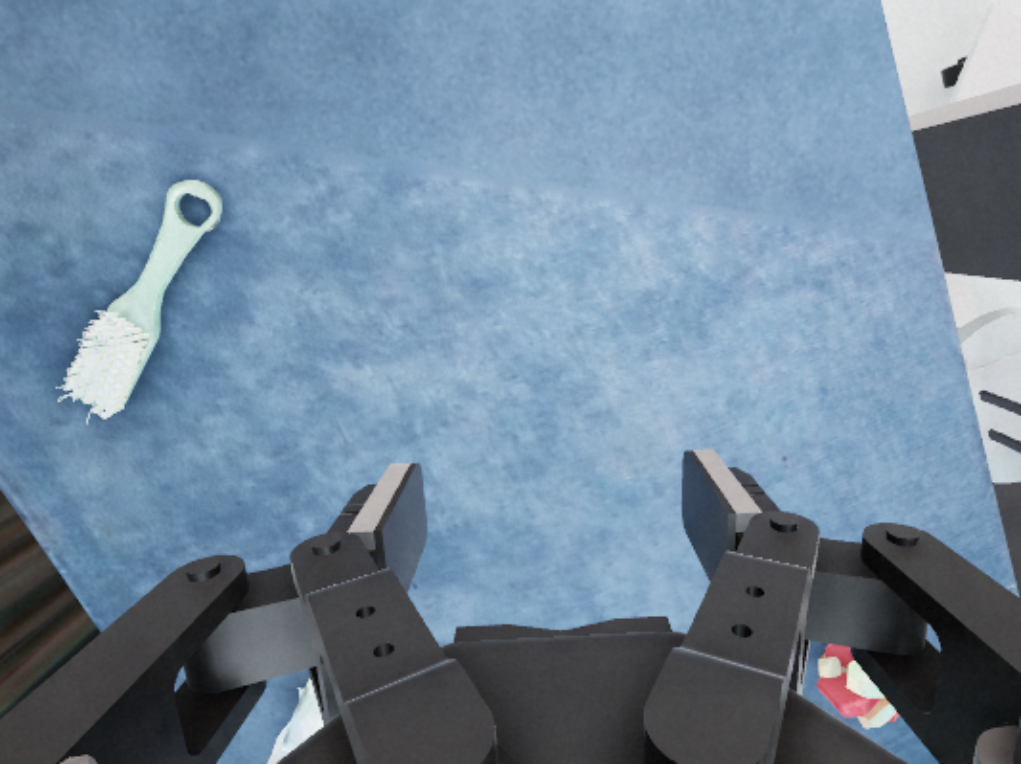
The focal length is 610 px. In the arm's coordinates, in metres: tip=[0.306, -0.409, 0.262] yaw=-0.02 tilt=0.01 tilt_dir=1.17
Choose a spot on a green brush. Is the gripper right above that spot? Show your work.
Green brush: at (94, 368)
Going straight down, the gripper lands at: (543, 331)
Error right in the image ≈ -0.275 m
Error up in the image ≈ -0.010 m
Image right, in the arm's axes = (cos(yaw), sin(yaw)) = (cos(-0.02), sin(-0.02)) = (1.000, -0.020)
Image up, in the arm's axes = (-sin(yaw), cos(yaw)) = (0.020, 1.000)
Move = error right * image right + error up * image up = -0.275 * (1.000, -0.020) + (-0.010) * (0.020, 1.000) = (-0.275, -0.004) m
Target = tip + move = (0.306, -0.409) + (-0.275, -0.004) = (0.031, -0.413) m
Distance to move = sqrt((-0.275)^2 + (-0.004)^2) = 0.275 m
Lined up (within 0.02 m)? 0.275 >= 0.02, so no
